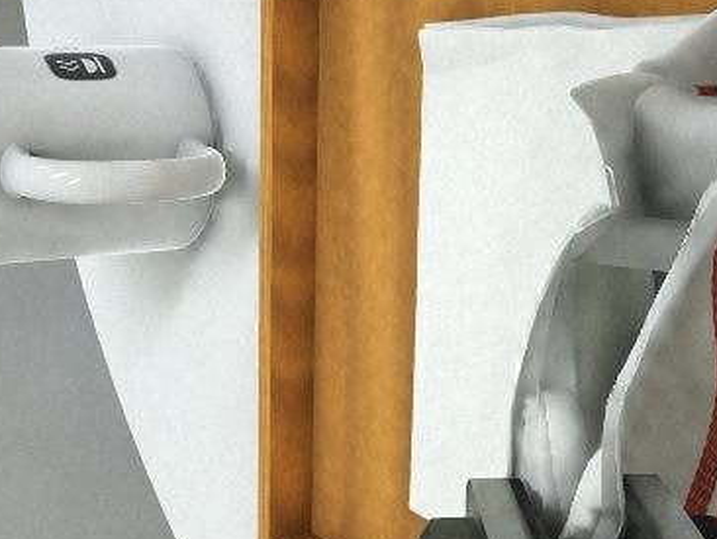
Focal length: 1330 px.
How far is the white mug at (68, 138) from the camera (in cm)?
50.0
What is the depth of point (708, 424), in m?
0.221
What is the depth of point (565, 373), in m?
0.162
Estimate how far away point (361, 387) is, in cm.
42.4
